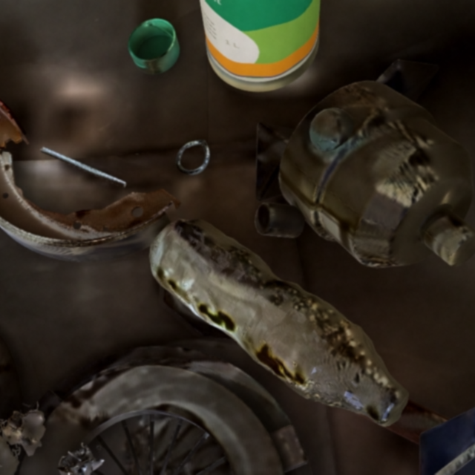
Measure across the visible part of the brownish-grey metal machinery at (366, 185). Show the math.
True size ≈ 13.2 cm
Opposite edges: (365, 81), (368, 267)
Size in the image = √((368 - 365)² + (267 - 81)²) = 186 px
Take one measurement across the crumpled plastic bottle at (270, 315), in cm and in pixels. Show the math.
True size ≈ 5.7 cm
Opposite edges: (245, 350), (295, 283)
Size in the image = √((295 - 245)² + (350 - 283)²) = 84 px
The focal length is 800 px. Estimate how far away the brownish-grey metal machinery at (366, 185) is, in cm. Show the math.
Depth = focal length · true size / size in the image = 800 · 13.2 / 186 = 56.8 cm
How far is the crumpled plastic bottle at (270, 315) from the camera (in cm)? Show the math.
Depth = focal length · true size / size in the image = 800 · 5.7 / 84 = 54.3 cm
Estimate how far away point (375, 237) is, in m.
0.530
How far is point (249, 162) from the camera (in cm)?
66.5
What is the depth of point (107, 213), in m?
0.645
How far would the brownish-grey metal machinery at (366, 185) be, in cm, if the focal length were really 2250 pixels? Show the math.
Depth = focal length · true size / size in the image = 2250 · 13.2 / 186 = 159.7 cm
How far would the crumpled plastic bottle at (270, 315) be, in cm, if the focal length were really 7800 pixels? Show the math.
Depth = focal length · true size / size in the image = 7800 · 5.7 / 84 = 529.3 cm
